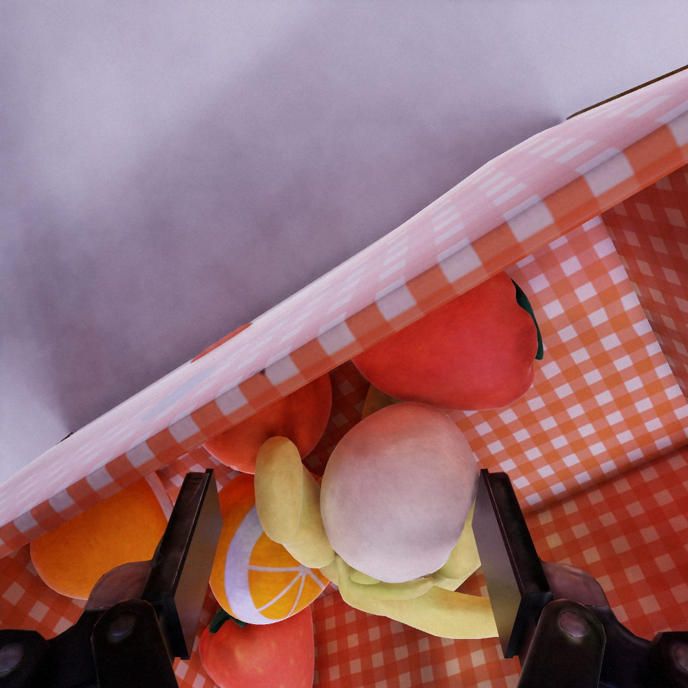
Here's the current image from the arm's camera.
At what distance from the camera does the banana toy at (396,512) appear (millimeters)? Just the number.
125

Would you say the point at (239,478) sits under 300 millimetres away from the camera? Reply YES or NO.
YES

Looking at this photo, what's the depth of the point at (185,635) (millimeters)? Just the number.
114

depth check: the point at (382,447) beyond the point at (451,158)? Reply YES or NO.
NO

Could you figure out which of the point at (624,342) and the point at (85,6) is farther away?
point at (624,342)

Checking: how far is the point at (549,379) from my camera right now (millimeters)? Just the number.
189

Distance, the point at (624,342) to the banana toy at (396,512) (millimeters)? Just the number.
106

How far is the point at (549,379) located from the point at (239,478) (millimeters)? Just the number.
114

